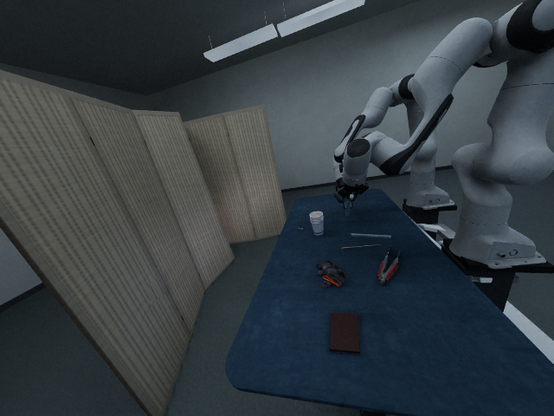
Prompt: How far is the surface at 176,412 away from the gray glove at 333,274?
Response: roughly 48.2 in

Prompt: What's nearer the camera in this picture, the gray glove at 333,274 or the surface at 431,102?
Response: the surface at 431,102

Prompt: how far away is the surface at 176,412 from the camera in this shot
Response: roughly 39.8 in

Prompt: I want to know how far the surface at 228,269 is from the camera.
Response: roughly 84.3 in

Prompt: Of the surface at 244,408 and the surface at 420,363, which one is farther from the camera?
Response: the surface at 244,408

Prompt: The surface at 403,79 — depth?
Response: roughly 33.5 in

